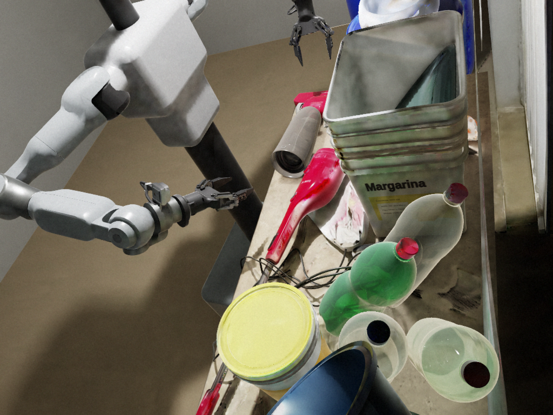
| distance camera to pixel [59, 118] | 108.5 centimeters. |
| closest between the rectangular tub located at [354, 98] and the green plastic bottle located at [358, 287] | The green plastic bottle. |
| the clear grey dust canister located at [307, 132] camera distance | 127.4 centimeters. |
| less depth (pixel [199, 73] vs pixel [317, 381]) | Pixel [317, 381]. |
